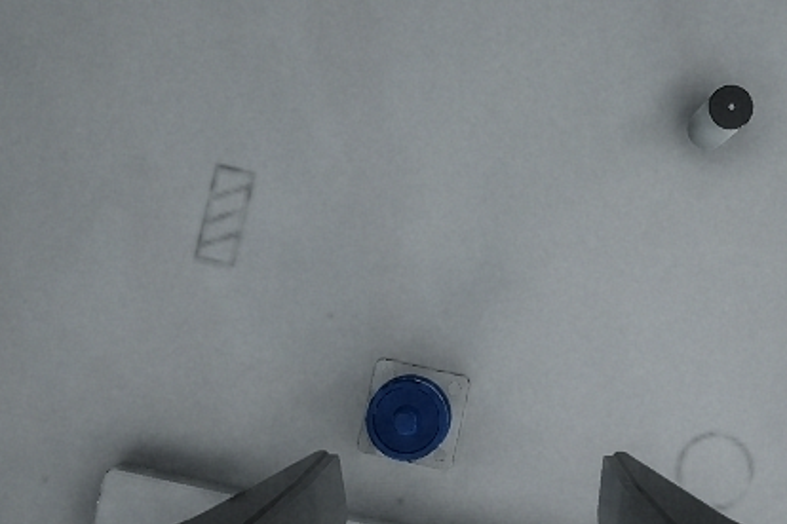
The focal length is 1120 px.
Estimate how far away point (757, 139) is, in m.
0.21
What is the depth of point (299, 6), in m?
0.21
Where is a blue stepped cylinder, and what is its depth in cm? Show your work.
Pixel: (413, 411)
Opposite edges: (379, 389), (437, 447)
Apparent size = sqrt((437 - 379)^2 + (447 - 389)^2) = 82 px
Actual size ≈ 1.3 cm
Depth = focal length * actual size / apparent size = 1120 * 1.3 / 82 = 17.8 cm
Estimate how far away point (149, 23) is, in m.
0.21
